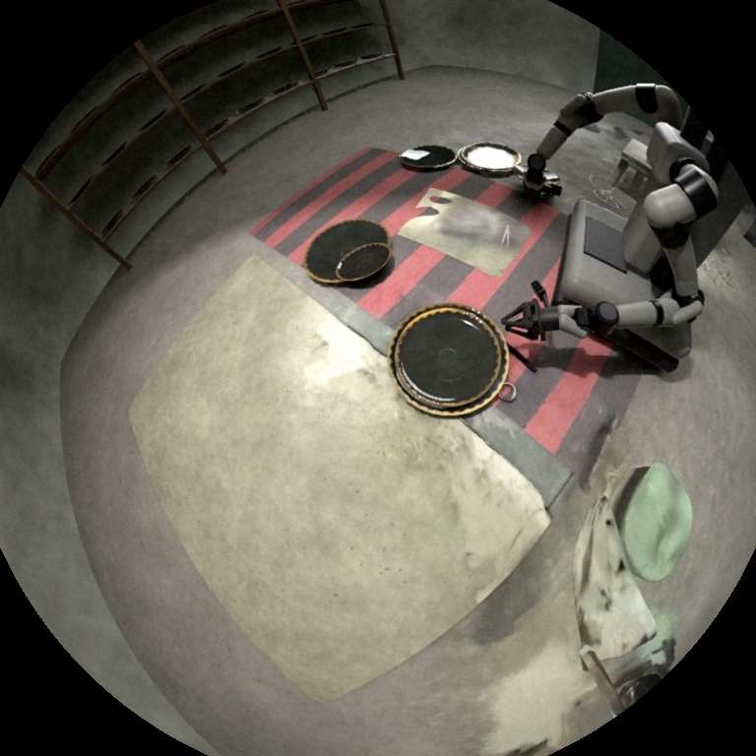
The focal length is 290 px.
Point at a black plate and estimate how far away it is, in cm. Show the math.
Pixel: (402, 389)
Opposite edges: (387, 358), (508, 358)
Size in pixels = 508 - 387 = 121 px
Physical size ~ 34.4 cm
Depth = focal length * physical size / size in pixels = 290 * 34.4 / 121 = 82.4 cm
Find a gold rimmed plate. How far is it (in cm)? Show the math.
Pixel: (462, 364)
Opposite edges: (394, 357), (501, 357)
Size in pixels = 501 - 394 = 107 px
Physical size ~ 30.1 cm
Depth = focal length * physical size / size in pixels = 290 * 30.1 / 107 = 81.6 cm
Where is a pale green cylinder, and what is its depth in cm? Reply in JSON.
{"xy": [647, 523], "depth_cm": 41.0}
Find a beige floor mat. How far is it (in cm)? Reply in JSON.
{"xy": [278, 398], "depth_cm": 87.6}
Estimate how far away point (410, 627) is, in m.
0.561
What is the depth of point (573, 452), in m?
0.632
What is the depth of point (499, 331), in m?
0.763
